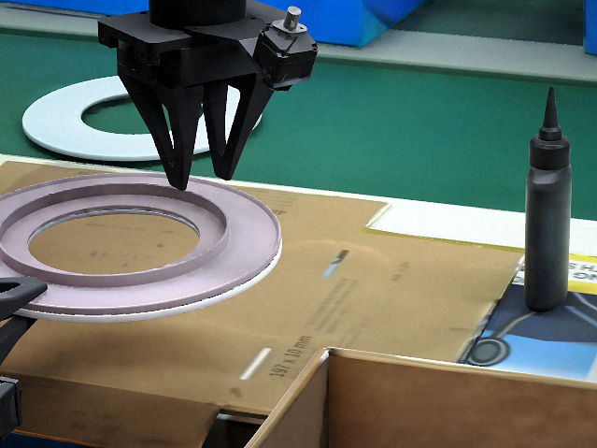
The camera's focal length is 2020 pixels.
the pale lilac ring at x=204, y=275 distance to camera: 114cm.
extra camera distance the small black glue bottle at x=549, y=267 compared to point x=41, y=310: 19cm.
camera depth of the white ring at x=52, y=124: 164cm.
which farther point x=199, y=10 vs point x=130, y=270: Point x=130, y=270.
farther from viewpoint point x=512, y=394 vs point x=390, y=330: Point x=390, y=330.
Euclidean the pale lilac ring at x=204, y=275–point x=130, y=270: 25cm.
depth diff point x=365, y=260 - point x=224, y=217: 19cm.
